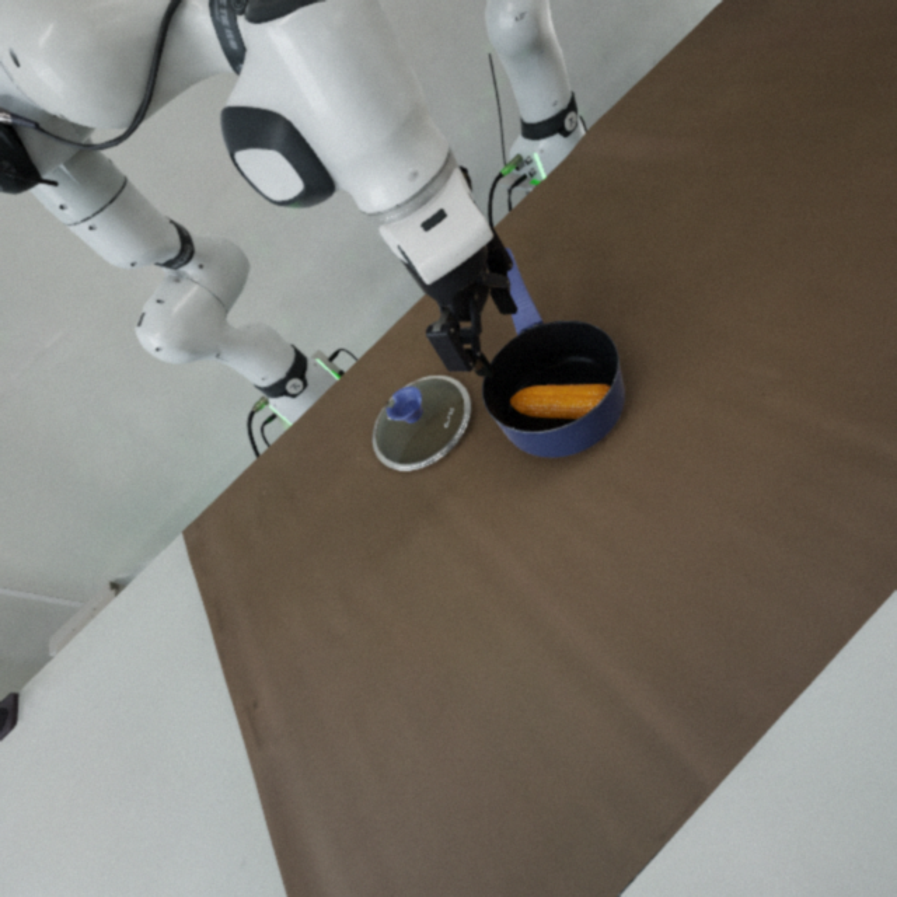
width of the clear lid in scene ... 0.17 m.
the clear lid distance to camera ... 0.71 m.
